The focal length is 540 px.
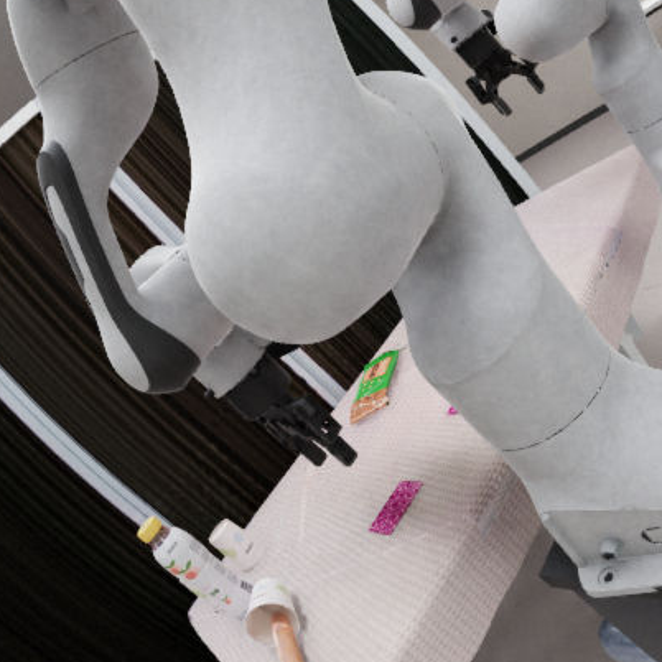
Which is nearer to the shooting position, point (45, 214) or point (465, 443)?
point (465, 443)

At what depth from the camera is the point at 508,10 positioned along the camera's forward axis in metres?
0.521

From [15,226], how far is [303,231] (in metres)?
1.122

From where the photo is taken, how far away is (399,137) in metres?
0.254

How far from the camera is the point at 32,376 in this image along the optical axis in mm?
1065

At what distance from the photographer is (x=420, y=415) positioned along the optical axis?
2.788ft

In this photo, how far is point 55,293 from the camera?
3.569 feet

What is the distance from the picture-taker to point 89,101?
0.383 meters

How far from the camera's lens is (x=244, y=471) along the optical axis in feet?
3.932

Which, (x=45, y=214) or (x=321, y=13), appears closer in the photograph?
(x=321, y=13)

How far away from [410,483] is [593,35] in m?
0.665

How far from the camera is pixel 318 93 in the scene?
22.8 centimetres

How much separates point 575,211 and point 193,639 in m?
1.210

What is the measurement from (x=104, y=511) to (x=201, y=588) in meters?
0.461

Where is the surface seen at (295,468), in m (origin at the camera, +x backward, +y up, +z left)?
(-1.112, -0.289, 0.078)

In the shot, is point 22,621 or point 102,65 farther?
point 22,621

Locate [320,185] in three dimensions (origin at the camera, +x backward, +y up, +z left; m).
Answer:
(-0.210, 0.058, 0.005)

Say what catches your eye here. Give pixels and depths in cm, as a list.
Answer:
- paper cup (221, 536): 87.3 cm
- white bottle (178, 559): 70.4 cm
- green snack bag (369, 402): 102.2 cm
